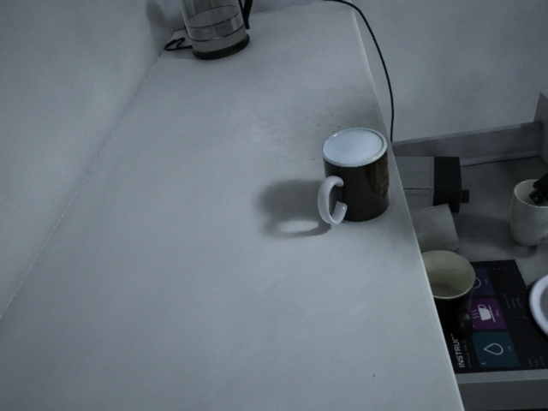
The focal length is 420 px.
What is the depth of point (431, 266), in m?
0.670
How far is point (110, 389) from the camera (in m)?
0.477
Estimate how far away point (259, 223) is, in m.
0.630
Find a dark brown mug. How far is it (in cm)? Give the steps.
Location: (366, 179)
Opposite edges: (349, 128), (355, 222)
Apparent span = sqrt((355 - 349)^2 + (222 - 128)^2) = 94 px
Actual span ≈ 13.0 cm
Depth = focal length * actual span / apparent span = 420 * 13.0 / 94 = 58.1 cm
